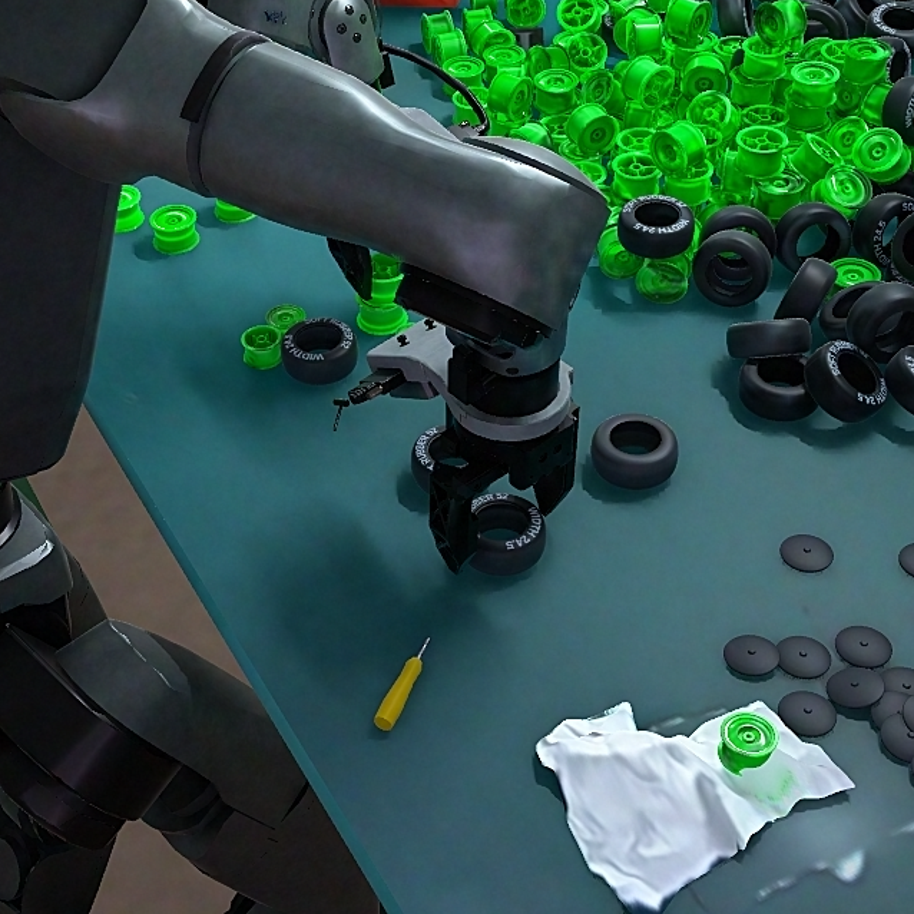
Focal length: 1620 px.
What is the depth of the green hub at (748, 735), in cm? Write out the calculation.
Actual size ≈ 3.0 cm
Opposite edges: (730, 771), (759, 715)
Size in the image = √((759 − 730)² + (771 − 715)²) = 63 px
Distance = focal length × actual size / size in the image = 1620 × 3.0 / 63 = 77.1 cm
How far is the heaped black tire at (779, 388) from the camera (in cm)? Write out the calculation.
Actual size ≈ 4.0 cm
Opposite edges: (737, 392), (806, 386)
Size in the image = √((806 − 737)² + (392 − 386)²) = 69 px
Distance = focal length × actual size / size in the image = 1620 × 4.0 / 69 = 93.9 cm
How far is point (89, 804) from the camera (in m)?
0.878
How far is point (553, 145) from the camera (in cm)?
120.1
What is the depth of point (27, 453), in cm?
83.9
